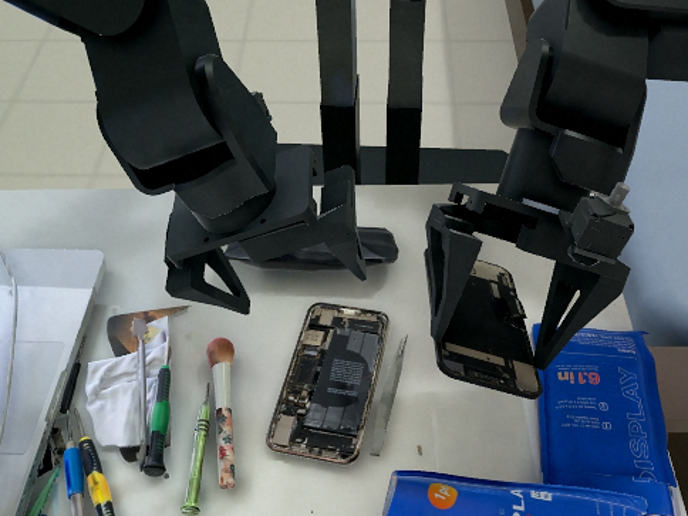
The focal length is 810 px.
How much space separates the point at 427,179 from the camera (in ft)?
5.097

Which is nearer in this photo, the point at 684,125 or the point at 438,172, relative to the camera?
the point at 684,125

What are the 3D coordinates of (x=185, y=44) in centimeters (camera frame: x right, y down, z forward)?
(-8.7, -11.7, 44.5)

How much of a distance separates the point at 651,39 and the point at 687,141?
2.700 feet

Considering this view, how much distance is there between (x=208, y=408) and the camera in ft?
2.143

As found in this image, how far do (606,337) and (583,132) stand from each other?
0.234 meters

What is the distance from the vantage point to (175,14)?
0.443 meters

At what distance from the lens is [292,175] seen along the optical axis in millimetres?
518

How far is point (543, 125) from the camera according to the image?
485 millimetres

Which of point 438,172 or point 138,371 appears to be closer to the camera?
point 138,371

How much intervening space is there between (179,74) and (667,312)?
815mm

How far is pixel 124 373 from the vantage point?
0.681 meters

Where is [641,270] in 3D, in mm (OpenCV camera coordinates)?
(408, 18, 1107)

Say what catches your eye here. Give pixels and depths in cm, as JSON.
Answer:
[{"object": "white cloth", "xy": [108, 384], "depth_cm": 67.5}, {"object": "brown printed card", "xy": [117, 324], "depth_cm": 72.0}, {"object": "floral handle brush", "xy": [219, 361], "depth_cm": 66.9}, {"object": "phone housing", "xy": [327, 448], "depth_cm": 62.9}, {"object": "black phone battery", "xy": [344, 404], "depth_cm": 65.1}]

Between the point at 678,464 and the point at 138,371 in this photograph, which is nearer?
the point at 138,371

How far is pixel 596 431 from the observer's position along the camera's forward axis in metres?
0.614

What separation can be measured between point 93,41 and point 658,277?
2.807 ft

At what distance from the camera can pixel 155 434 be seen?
62.9 centimetres
